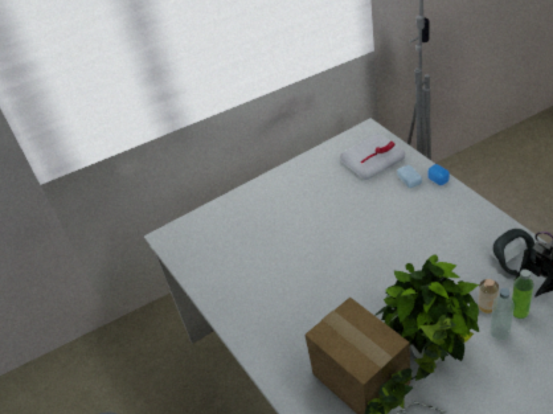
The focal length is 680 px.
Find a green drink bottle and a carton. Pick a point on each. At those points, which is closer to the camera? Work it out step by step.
Green drink bottle: at (519, 300), depth ≈ 229.0 cm
Carton: at (351, 343), depth ≈ 206.8 cm
Compare the depths: 206.8 < 229.0
Answer: carton
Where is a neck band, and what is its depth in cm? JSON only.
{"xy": [502, 251], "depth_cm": 246.5}
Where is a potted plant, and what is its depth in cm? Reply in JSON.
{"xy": [427, 311], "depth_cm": 205.3}
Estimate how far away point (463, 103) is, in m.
3.983
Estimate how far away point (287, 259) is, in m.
2.650
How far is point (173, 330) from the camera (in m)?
3.373
